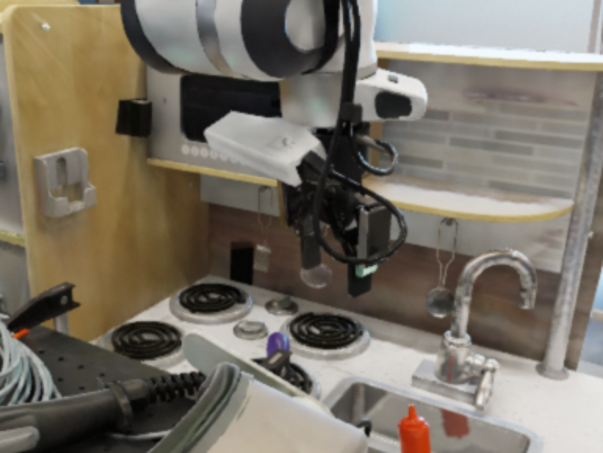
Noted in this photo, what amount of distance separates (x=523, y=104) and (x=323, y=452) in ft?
2.22

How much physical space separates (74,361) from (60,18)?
42.7 centimetres

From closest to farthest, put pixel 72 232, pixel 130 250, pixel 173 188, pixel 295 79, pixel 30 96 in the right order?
pixel 295 79
pixel 30 96
pixel 72 232
pixel 130 250
pixel 173 188

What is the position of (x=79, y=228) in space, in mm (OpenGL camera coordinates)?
(-300, -2, -880)

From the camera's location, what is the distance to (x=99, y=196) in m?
0.91

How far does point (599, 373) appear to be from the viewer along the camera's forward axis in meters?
2.04

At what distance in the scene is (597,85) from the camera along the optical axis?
2.583ft

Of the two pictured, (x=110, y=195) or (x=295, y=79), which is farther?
(x=110, y=195)

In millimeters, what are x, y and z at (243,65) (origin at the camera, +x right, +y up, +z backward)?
(-43, 118, -487)

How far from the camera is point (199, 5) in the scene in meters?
0.48

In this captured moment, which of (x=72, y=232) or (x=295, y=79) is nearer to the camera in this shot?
(x=295, y=79)

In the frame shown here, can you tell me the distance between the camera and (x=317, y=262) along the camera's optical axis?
71.0 centimetres

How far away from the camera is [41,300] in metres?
0.65

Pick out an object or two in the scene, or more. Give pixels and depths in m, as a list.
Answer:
- faucet handle (486, 389): 0.812 m

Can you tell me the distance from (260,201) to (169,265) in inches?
7.24

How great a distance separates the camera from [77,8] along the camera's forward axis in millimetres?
811

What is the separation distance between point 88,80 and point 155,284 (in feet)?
1.16

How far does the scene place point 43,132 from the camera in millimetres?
797
